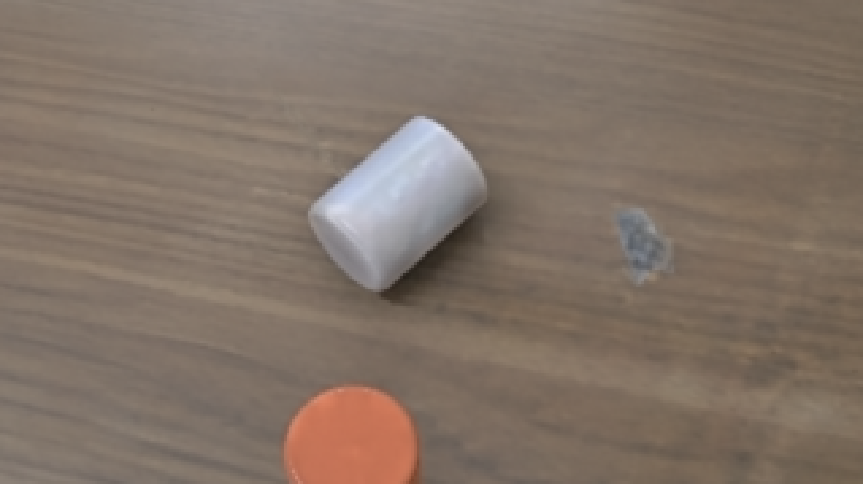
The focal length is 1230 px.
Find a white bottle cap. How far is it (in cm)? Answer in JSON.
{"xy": [420, 193], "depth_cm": 35.4}
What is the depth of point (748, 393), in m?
0.355
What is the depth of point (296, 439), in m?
0.244
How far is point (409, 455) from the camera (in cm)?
24.2
